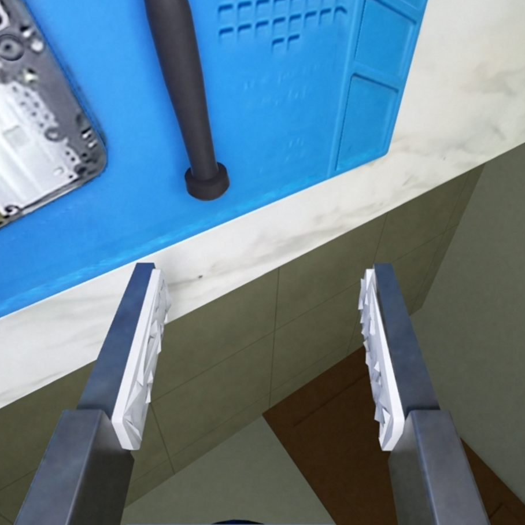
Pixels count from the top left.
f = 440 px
- the black screwdriver left/right of gripper: Left.
- fingertips to the point at (x=79, y=52): 9.4 centimetres.
- fingertips to the point at (x=81, y=101): 9.0 centimetres.
- left/right shift for the point at (x=76, y=37): 5.8 centimetres to the left.
